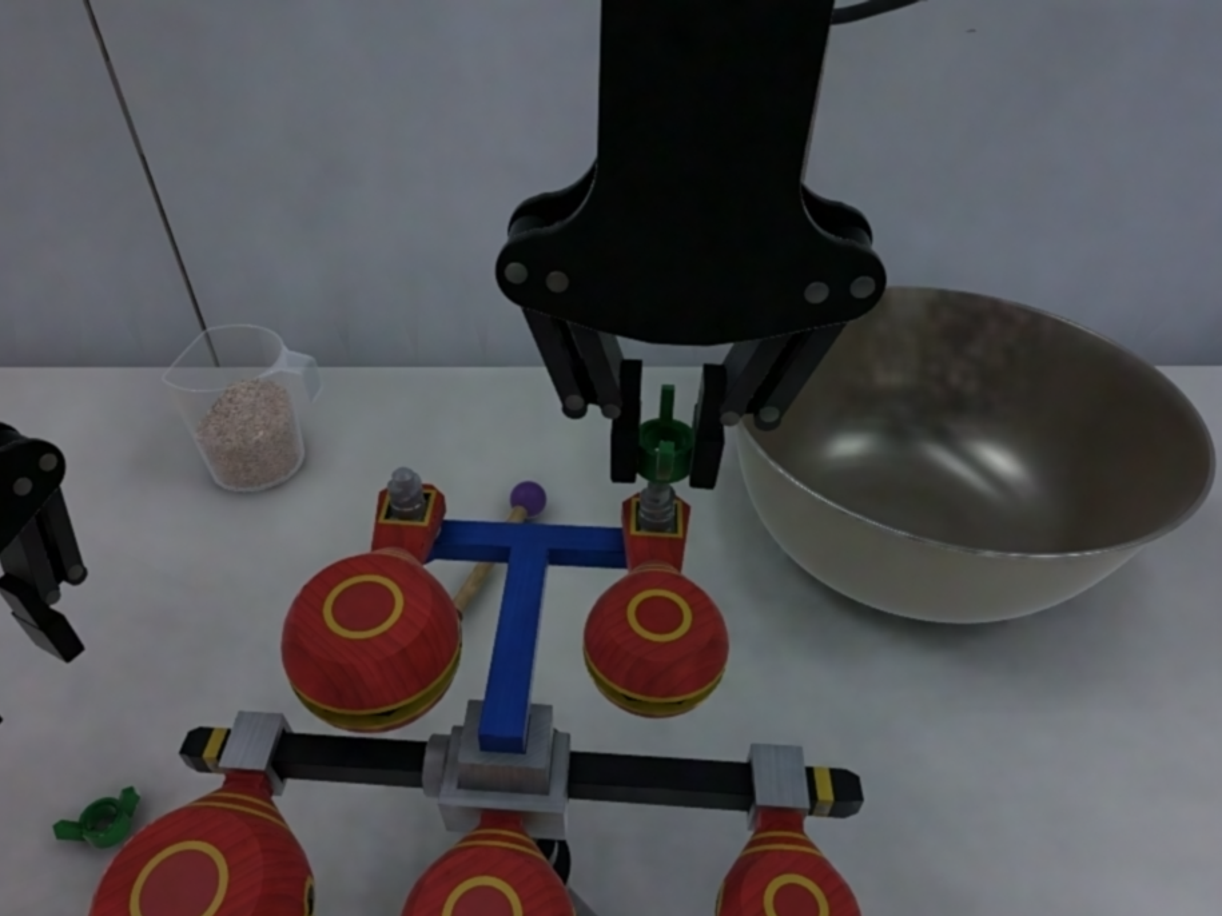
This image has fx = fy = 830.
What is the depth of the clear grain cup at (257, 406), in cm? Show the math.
Actual size ≈ 9.9 cm
Opposite edges: (216, 327), (292, 473)
Size in pixels = √((292 - 216)² + (473 - 327)²) = 165 px
Depth = focal length · actual size / size in pixels = 830 · 9.9 / 165 = 49.8 cm
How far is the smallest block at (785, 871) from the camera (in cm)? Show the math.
Actual size ≈ 2.9 cm
Opposite edges: (717, 896), (826, 857)
Size in pixels = √((826 - 717)² + (896 - 857)²) = 116 px
Depth = focal length · actual size / size in pixels = 830 · 2.9 / 116 = 20.8 cm
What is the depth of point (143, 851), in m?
0.212
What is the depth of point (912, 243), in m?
0.535
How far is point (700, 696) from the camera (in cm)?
22.6
